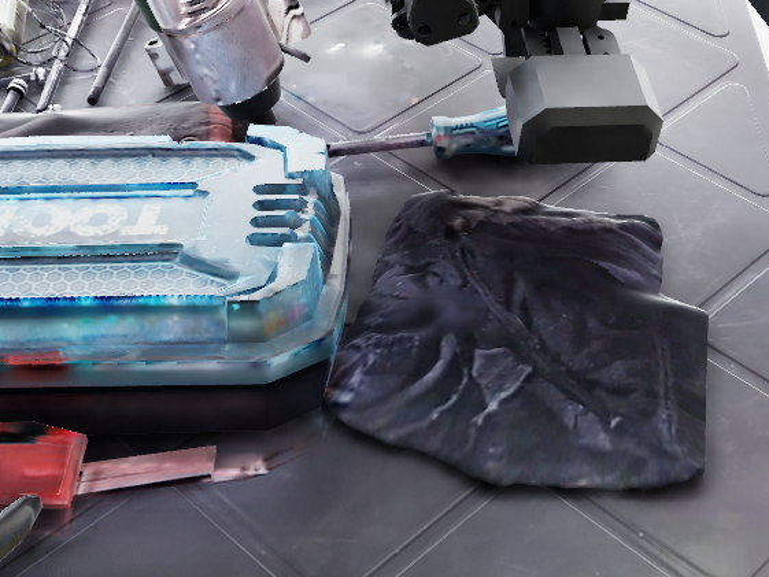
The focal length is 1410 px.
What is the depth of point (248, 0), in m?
0.66
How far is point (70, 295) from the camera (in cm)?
54.5
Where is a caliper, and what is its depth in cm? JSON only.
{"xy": [148, 468], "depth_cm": 56.1}
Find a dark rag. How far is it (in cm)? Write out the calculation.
Position in the image: (511, 352)
Opposite edges: (350, 325), (707, 360)
Span in the image = √((707 − 350)² + (360 − 325)²) = 359 px
Actual span ≈ 15.4 cm
Distance = focal length × actual span / span in the image = 1410 × 15.4 / 359 = 60.5 cm
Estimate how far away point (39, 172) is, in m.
0.61
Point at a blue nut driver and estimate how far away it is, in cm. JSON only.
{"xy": [458, 133], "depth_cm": 70.7}
